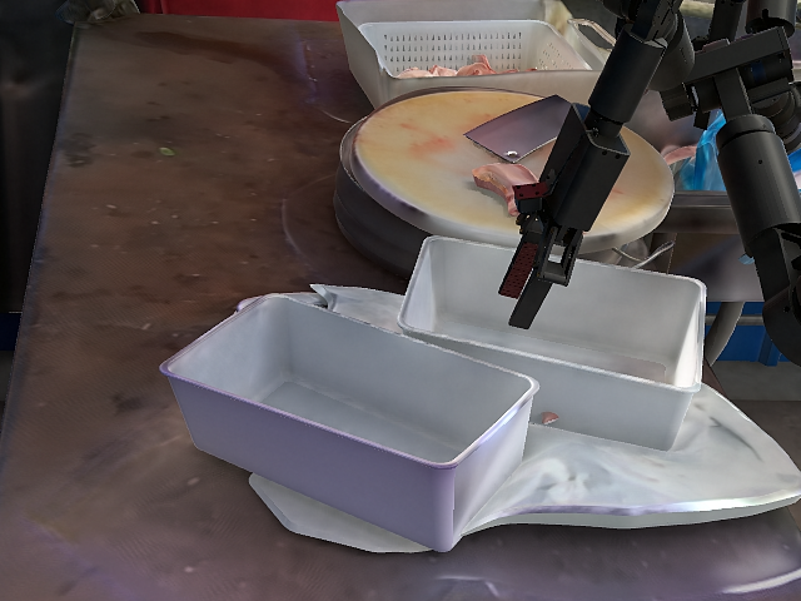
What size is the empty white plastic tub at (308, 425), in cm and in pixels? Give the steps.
Actual span ≈ 36.1 cm
Edges: (169, 359), (511, 473)
Span in the image = √((511 − 169)² + (473 − 359)²) = 360 px
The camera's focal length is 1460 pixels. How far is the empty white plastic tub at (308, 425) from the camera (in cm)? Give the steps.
Distance = focal length × actual span ÷ span in the image = 1460 × 36.1 ÷ 360 = 146.4 cm
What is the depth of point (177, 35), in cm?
242.7
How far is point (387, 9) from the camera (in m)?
2.325
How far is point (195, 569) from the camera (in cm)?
135.6
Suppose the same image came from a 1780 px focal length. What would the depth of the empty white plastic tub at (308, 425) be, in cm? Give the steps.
Distance = focal length × actual span ÷ span in the image = 1780 × 36.1 ÷ 360 = 178.5 cm
